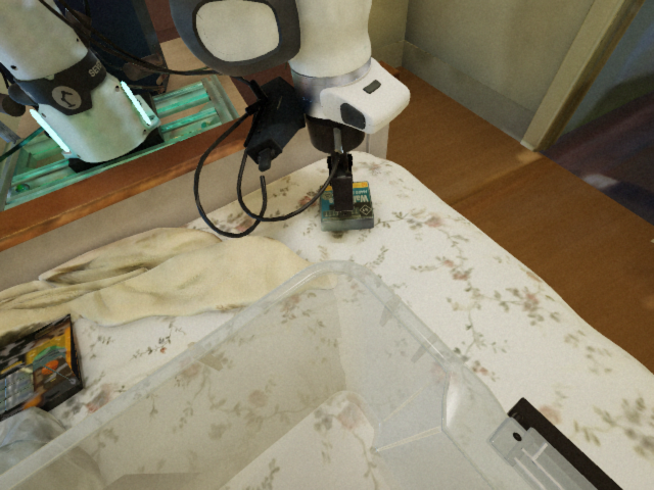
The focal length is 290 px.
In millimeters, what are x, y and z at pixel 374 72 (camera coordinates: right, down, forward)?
(50, -181, 306)

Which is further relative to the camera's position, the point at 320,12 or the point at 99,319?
the point at 99,319

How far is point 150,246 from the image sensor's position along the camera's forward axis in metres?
0.49

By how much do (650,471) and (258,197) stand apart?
623 millimetres

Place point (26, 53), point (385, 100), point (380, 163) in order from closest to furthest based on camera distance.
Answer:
1. point (385, 100)
2. point (26, 53)
3. point (380, 163)

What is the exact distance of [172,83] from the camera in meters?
0.81

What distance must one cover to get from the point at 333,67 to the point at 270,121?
0.09m

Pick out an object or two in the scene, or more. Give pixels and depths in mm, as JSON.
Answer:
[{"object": "cream cloth", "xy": [231, 267], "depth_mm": 436}]

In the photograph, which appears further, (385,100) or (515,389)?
(515,389)

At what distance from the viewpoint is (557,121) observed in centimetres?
153.8

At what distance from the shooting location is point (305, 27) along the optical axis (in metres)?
0.25

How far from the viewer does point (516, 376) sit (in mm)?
348

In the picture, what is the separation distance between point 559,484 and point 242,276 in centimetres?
39.2

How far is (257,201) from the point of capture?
0.56 meters

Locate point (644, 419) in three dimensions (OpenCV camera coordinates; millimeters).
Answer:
(343, 188, 315)

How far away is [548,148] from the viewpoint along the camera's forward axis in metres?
1.69

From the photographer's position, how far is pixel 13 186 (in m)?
0.55

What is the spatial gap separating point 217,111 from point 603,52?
1.67 m
